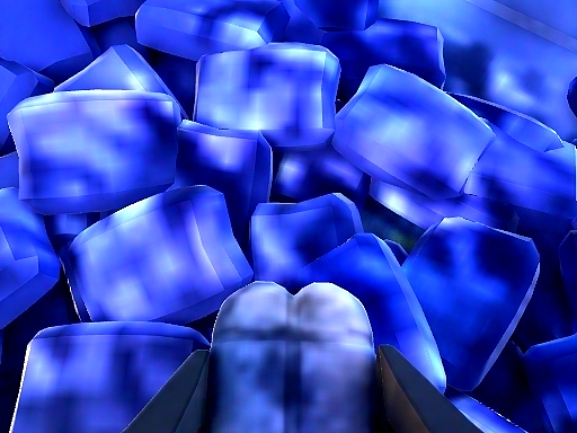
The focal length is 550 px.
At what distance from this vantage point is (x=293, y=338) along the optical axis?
11.0 cm

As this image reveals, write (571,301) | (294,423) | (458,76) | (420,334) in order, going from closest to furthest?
(294,423) → (420,334) → (571,301) → (458,76)

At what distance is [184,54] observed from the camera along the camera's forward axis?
0.601ft

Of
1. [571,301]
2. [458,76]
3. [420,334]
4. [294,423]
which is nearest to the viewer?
[294,423]

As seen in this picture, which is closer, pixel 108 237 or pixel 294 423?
pixel 294 423

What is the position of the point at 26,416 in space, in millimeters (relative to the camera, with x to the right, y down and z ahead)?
(-62, 47, 129)

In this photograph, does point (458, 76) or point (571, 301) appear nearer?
point (571, 301)

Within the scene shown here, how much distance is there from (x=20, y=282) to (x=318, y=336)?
0.078 metres

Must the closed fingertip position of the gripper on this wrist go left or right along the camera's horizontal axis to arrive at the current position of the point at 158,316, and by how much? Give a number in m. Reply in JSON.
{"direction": "left", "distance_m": 0.035}

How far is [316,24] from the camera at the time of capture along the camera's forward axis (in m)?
0.195

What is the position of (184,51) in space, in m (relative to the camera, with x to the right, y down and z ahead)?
(-0.035, -0.055, 0.182)

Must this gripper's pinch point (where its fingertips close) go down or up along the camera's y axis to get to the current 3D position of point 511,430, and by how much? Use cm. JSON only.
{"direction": "down", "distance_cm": 2.2}

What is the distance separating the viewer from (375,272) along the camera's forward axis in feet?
0.454

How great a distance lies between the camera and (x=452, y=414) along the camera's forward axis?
0.080m

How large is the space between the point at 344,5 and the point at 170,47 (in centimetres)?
6.3

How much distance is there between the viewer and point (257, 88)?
6.73 inches

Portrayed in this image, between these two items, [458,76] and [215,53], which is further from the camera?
[458,76]

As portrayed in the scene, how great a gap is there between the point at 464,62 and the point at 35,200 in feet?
0.522

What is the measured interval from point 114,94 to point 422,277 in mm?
104

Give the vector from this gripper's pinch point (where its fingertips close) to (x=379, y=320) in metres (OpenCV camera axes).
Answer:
(0.021, -0.007, 0.019)

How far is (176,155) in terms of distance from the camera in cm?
16.2

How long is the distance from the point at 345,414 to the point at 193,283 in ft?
0.175

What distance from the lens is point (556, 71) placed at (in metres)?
0.208

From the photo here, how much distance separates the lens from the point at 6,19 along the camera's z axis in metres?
0.181

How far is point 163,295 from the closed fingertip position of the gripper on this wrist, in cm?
4.4

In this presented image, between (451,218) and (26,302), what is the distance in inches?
4.81

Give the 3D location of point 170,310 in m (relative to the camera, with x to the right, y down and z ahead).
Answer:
(-0.030, 0.024, 0.141)
